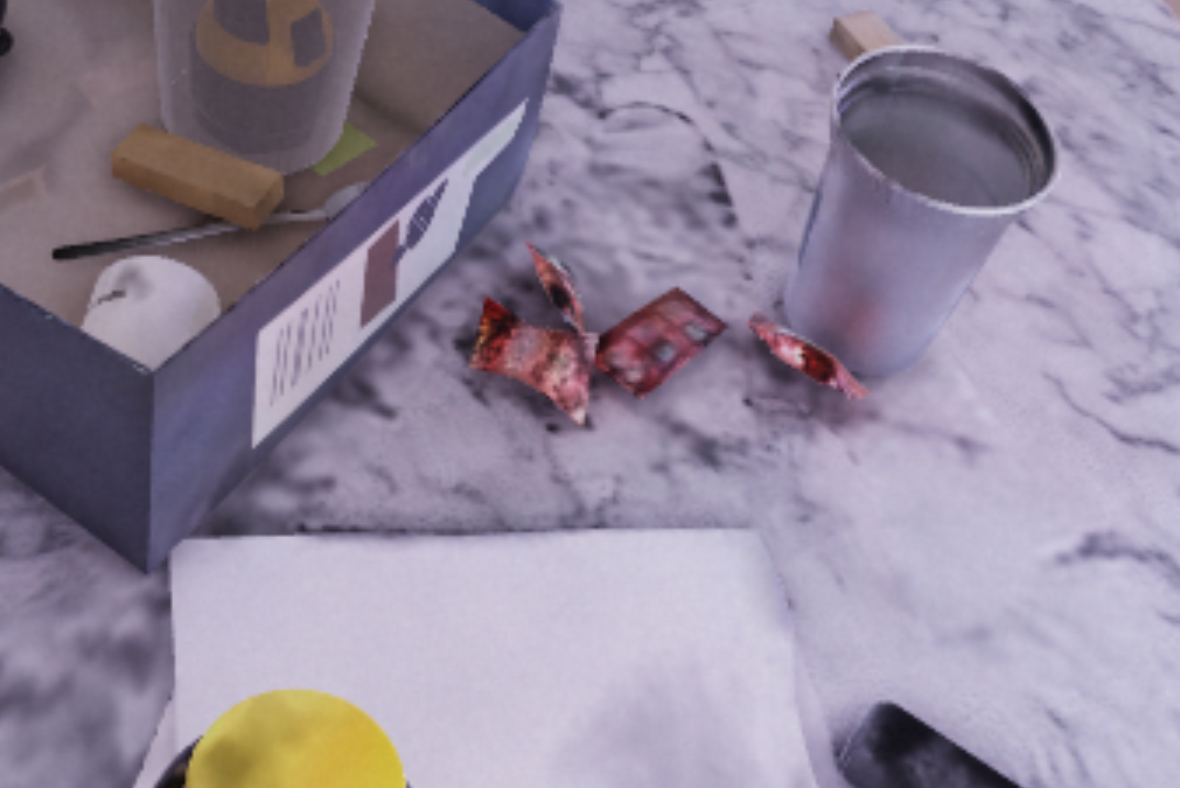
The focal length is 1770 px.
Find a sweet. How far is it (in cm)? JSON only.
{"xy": [523, 344], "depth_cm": 74.9}
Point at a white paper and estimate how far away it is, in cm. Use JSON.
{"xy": [698, 618], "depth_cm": 68.1}
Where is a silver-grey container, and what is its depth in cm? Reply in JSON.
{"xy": [912, 173], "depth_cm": 79.3}
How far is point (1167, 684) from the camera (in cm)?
69.0
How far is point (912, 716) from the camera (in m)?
0.644
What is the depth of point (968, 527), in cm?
73.2
